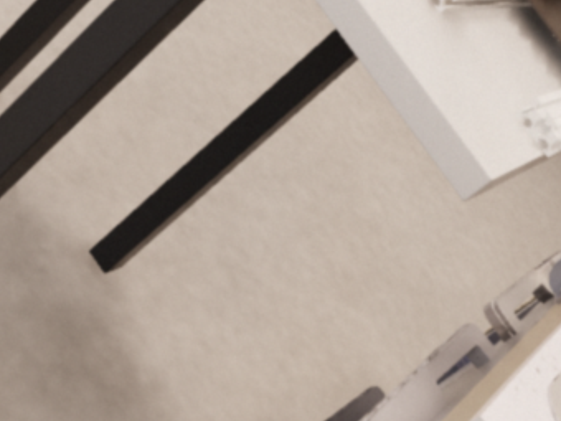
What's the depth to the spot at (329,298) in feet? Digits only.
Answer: 6.0
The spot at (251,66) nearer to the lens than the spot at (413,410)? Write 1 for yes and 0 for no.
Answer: 0
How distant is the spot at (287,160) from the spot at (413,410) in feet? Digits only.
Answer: 3.8
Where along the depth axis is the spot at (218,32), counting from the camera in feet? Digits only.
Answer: 6.9
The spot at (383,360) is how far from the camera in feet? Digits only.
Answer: 6.0
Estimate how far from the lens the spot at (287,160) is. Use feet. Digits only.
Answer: 6.5
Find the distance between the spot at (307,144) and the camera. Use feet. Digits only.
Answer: 6.8
